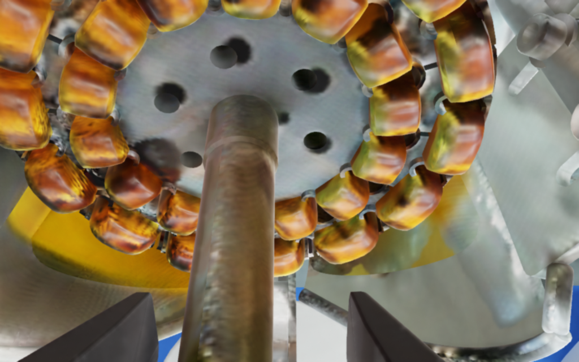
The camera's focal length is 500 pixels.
Behind the spot at (221, 349), at a greater camera distance, sits the spot at (189, 171), by 6.6 cm.
The actual distance between the spot at (56, 208) and the spot at (464, 145) is close to 11.6 cm.
Looking through the camera, the spot at (406, 89) is about 12.5 cm away.
The spot at (227, 86) is at a depth of 12.7 cm.
The distance from the camera to the spot at (464, 145) is 13.1 cm.
